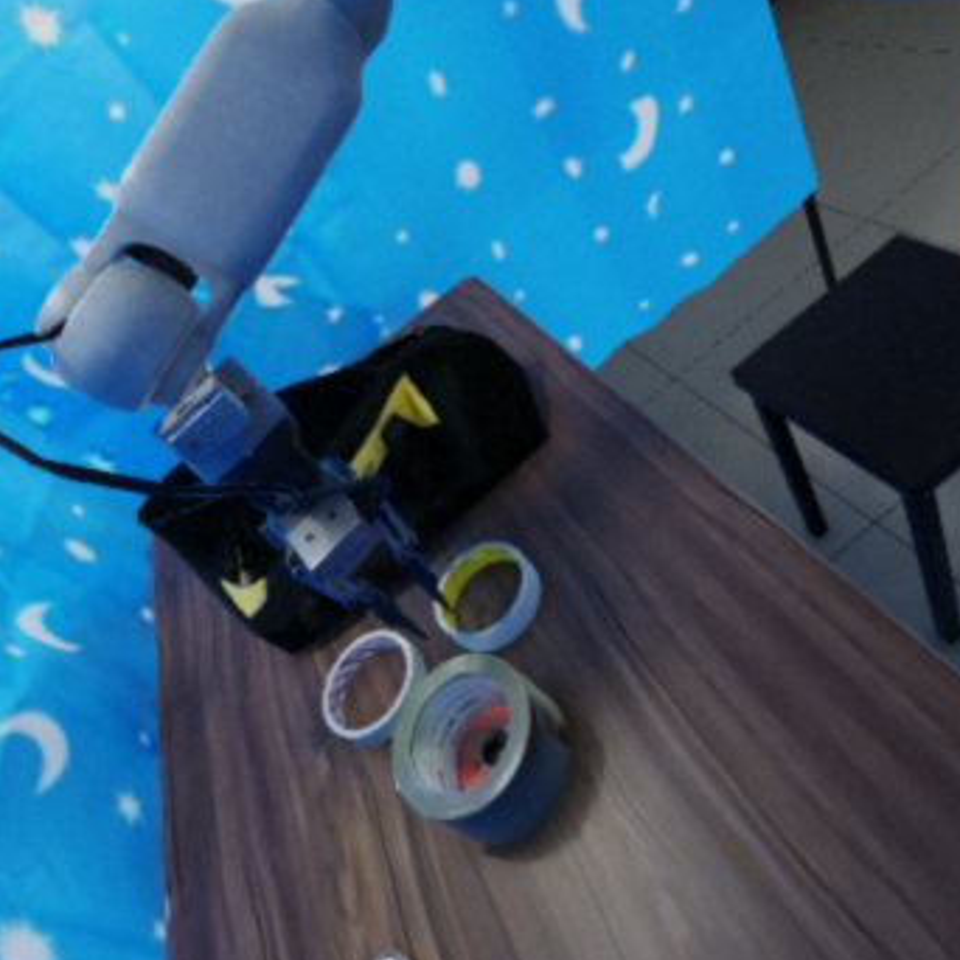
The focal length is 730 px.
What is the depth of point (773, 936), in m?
0.41
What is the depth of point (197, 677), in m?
0.80
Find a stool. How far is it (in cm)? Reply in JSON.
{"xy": [908, 310], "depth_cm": 97.6}
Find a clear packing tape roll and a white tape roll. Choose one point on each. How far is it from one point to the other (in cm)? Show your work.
Clear packing tape roll: at (439, 798), depth ~ 49.1 cm
White tape roll: at (517, 624), depth ~ 61.2 cm
Difference in the image plane ~ 10.3 cm
Depth difference = 61.2 - 49.1 = 12.1 cm
Straight-line distance = sqrt(difference in the image plane**2 + depth difference**2) = sqrt(10.3**2 + 12.1**2) = 15.9 cm
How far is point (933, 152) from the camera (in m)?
1.79
